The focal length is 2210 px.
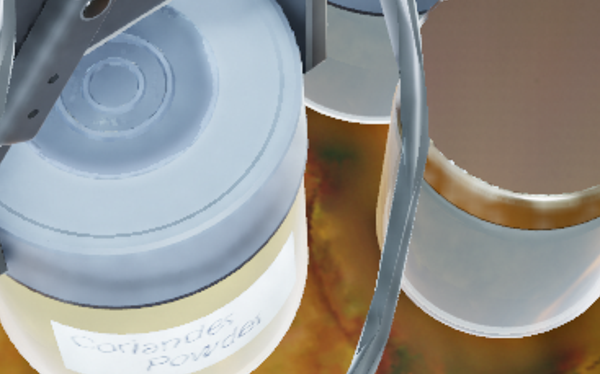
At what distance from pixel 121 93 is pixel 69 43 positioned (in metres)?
0.069

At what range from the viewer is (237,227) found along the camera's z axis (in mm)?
456

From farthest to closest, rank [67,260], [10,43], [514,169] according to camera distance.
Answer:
[514,169] > [67,260] > [10,43]

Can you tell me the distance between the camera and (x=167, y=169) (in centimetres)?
45.5

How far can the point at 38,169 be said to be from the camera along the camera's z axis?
17.93 inches

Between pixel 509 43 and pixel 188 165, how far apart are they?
0.156m

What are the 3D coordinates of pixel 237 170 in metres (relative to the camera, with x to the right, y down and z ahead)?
(-0.013, -0.003, 0.454)

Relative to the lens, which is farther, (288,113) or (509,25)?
(509,25)

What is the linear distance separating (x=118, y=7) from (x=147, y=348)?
0.106 metres

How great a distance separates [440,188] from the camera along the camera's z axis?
0.579 meters

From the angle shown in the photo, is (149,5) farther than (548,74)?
No

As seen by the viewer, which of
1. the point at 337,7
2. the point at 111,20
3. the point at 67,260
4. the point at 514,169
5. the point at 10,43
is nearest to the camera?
the point at 10,43

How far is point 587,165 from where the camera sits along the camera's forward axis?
56.9cm

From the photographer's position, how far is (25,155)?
1.499 feet

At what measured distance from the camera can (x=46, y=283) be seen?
46.4cm

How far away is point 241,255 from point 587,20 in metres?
0.161

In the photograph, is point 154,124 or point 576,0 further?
point 576,0

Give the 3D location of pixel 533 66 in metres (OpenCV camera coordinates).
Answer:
(0.062, -0.032, 0.582)

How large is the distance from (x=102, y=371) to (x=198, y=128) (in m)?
0.074

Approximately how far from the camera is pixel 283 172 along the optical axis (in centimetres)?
46.1

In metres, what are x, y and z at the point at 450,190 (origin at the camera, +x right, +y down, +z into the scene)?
(0.039, 0.001, 0.576)

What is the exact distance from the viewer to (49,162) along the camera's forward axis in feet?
1.497

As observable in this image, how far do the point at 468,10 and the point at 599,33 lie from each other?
0.035 meters
